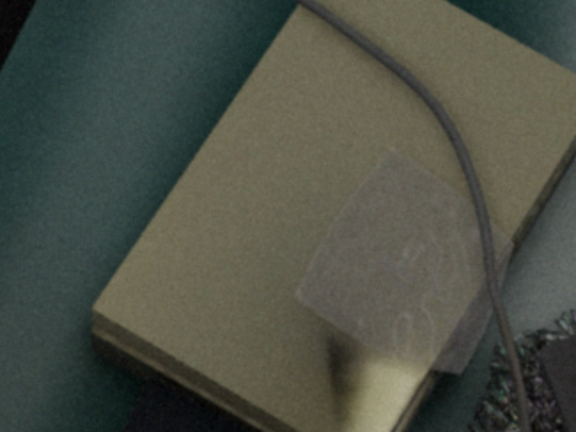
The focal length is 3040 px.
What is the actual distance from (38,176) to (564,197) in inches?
12.91

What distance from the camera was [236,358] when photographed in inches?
70.00

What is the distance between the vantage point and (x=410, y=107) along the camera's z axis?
1846mm

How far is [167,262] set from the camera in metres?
1.798

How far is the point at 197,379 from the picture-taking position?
1.787 meters

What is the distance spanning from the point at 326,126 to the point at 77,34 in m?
0.187

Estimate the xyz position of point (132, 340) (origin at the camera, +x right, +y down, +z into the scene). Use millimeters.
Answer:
(-92, 74, 1793)

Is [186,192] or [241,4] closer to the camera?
[186,192]

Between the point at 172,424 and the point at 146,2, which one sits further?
the point at 146,2

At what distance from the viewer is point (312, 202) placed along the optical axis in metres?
1.818

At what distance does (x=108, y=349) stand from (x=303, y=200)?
147mm

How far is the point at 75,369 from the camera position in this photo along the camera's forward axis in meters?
1.835

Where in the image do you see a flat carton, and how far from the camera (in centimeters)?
(342, 409), 177.0 centimeters

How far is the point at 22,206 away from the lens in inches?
73.74

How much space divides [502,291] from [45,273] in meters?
0.281

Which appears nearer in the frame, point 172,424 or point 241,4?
point 172,424

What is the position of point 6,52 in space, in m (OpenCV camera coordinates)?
(-0.254, -0.148, 2.737)

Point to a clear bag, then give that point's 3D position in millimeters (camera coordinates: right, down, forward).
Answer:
(431, 300), at (85, 50, 1789)

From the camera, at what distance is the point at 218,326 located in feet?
5.856

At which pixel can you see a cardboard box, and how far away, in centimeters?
[126, 360], 181.8 centimeters
